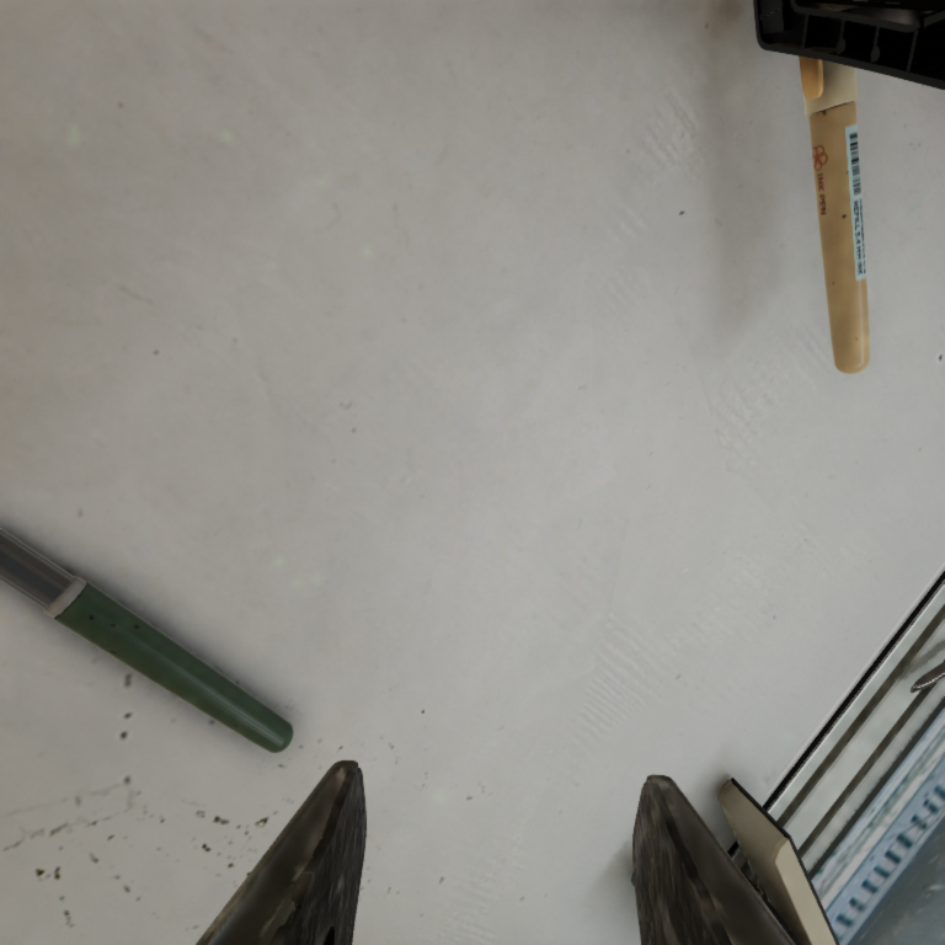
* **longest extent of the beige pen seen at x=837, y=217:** 79 millimeters
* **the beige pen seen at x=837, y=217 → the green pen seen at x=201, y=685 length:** 235 millimeters
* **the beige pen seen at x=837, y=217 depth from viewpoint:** 196 millimeters
